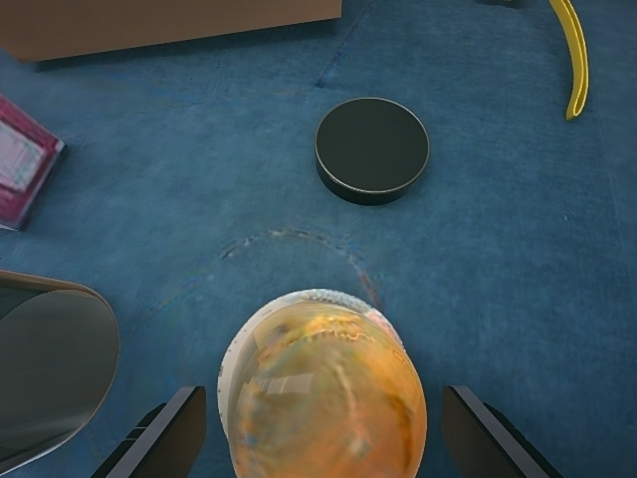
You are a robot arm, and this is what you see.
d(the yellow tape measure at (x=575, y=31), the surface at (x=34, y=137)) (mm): 345
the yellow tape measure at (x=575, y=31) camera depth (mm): 176
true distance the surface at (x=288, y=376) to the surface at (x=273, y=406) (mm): 8
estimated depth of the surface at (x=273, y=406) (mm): 75
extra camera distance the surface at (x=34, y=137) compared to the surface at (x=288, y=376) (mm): 73
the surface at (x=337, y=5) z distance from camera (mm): 183
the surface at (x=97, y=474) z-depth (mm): 63
